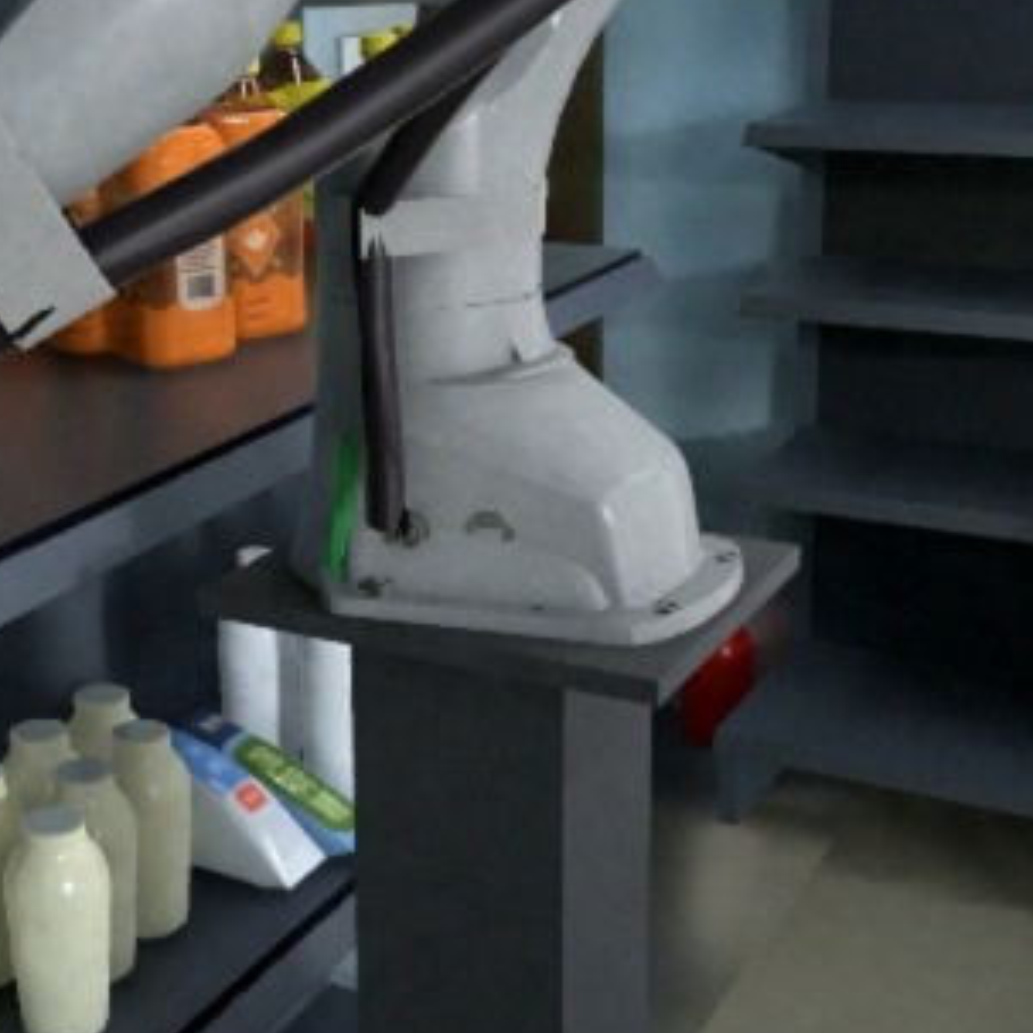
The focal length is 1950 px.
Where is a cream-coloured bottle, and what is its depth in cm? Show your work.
Position in the image: (69, 986)
Endpoints: (10, 925), (109, 925)
Span in the image = 109 - 10 = 99 px
Actual span: about 6.2 cm
Distance = focal length * actual span / span in the image = 1950 * 6.2 / 99 = 122.1 cm
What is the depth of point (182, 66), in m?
0.49
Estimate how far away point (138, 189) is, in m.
1.39
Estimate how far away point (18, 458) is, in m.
1.21
